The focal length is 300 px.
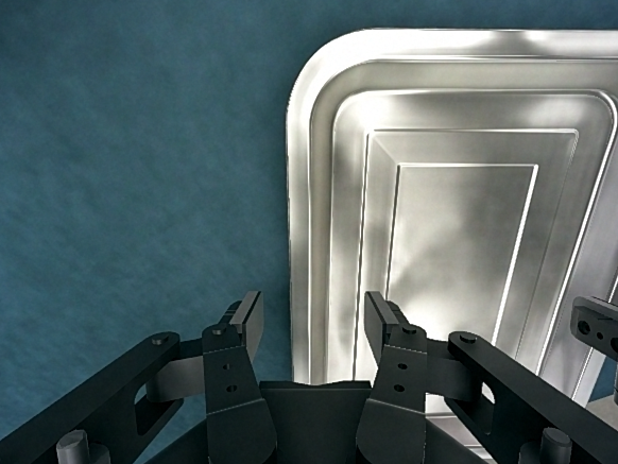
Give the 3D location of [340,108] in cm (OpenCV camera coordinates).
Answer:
(1.6, -6.1, 14.7)

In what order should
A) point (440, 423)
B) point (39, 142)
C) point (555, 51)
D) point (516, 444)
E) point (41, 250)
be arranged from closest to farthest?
point (516, 444) → point (555, 51) → point (39, 142) → point (41, 250) → point (440, 423)

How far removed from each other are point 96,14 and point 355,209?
153 millimetres

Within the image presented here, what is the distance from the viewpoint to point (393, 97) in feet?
0.477

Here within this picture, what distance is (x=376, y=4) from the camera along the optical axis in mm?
134

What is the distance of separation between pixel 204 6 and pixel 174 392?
6.26 inches

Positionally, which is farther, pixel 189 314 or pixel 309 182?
pixel 189 314

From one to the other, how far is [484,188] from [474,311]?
7.9 cm

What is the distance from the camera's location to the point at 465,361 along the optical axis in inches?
3.72

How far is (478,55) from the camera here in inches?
4.86

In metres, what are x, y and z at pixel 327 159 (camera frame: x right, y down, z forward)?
(0.010, -0.037, 0.154)

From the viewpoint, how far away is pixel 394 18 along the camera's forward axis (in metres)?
0.136

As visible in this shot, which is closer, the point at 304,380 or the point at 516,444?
the point at 516,444

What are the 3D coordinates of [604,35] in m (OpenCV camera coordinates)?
(0.123, -0.082, 0.120)

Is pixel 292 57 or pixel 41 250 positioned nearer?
pixel 292 57

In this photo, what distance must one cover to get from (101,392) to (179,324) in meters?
0.121

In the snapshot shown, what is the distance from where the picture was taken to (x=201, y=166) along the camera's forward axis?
0.160 metres

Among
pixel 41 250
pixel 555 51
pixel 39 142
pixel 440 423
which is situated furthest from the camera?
pixel 440 423

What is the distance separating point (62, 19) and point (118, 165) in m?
0.067

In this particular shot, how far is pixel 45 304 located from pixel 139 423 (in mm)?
149

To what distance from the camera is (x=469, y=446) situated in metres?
0.206

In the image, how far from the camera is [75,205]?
0.552 ft

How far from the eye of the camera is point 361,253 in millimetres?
174
